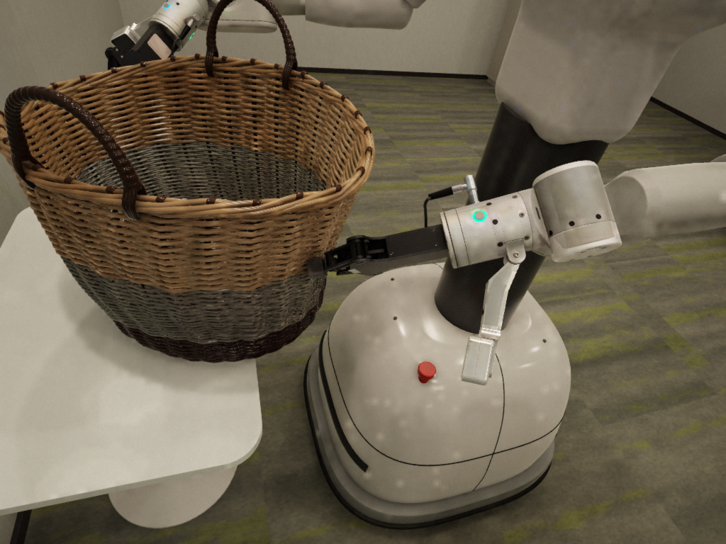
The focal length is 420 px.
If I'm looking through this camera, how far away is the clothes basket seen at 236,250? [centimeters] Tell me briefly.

It's about 40.7 cm away.

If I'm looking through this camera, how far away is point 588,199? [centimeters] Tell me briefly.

It's about 37.0 cm away.

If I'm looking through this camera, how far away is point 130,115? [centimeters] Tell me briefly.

It's about 63.7 cm away.

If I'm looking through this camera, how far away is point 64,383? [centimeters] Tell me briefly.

It's about 55.4 cm away.

